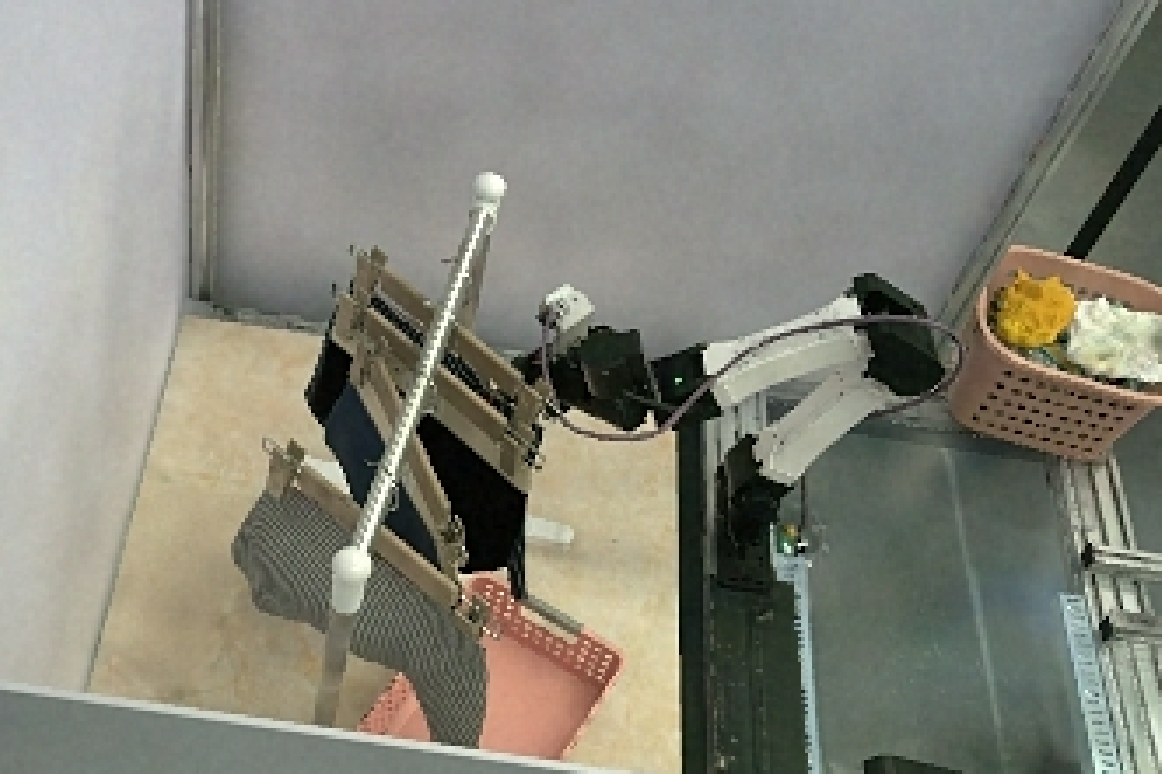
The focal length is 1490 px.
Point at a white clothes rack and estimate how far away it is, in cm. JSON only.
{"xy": [341, 628], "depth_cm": 123.7}
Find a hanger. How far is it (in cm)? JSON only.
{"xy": [470, 625], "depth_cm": 126.6}
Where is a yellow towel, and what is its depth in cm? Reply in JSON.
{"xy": [1023, 309], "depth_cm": 198.5}
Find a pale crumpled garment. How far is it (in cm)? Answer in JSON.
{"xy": [1118, 344], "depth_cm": 199.3}
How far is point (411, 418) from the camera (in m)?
1.287
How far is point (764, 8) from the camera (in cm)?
169.0
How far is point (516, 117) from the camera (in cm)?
184.2
